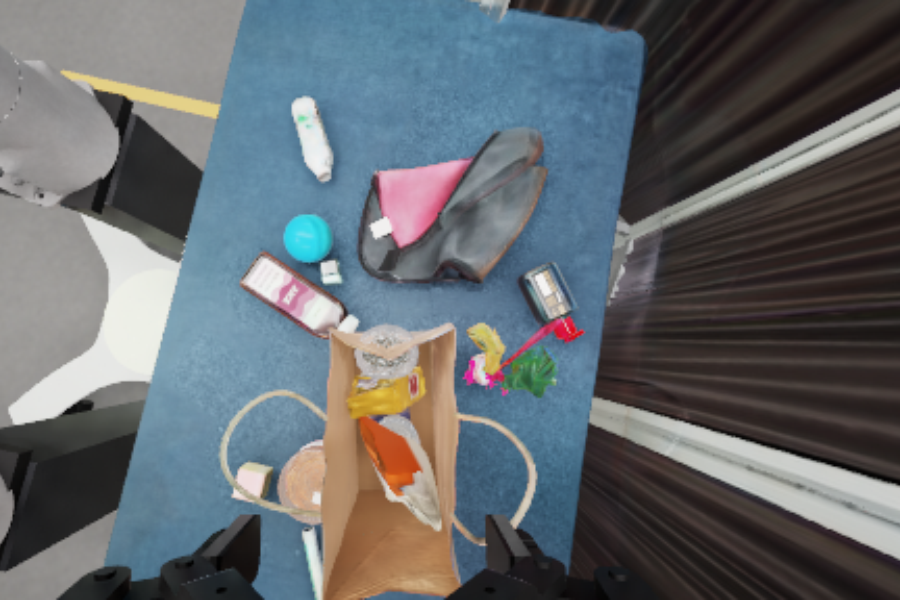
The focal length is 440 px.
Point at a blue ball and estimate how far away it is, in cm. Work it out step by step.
Position in the image: (315, 238)
Edge pixels: (283, 238), (332, 238)
Size in pixels = 332 − 283 = 49 px
Real size ≈ 6.2 cm
Depth = focal length × real size / size in pixels = 440 × 6.2 / 49 = 55.7 cm
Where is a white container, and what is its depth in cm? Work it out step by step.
Position in the image: (309, 109)
Edge pixels: (303, 98), (324, 181)
Size in pixels = √((324 − 303)² + (181 − 98)²) = 86 px
Real size ≈ 12.0 cm
Depth = focal length × real size / size in pixels = 440 × 12.0 / 86 = 61.4 cm
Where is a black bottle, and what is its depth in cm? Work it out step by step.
Position in the image: (544, 309)
Edge pixels: (527, 305), (567, 285)
Size in pixels = √((567 − 527)² + (305 − 285)²) = 45 px
Real size ≈ 5.6 cm
Depth = focal length × real size / size in pixels = 440 × 5.6 / 45 = 54.8 cm
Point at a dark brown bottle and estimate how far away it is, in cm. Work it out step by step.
Position in the image: (290, 286)
Edge pixels: (283, 315), (307, 279)
Size in pixels = √((307 − 283)² + (315 − 279)²) = 43 px
Real size ≈ 5.4 cm
Depth = focal length × real size / size in pixels = 440 × 5.4 / 43 = 55.3 cm
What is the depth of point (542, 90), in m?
0.631
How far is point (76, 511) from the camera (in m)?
0.681
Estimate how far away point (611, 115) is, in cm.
62.6
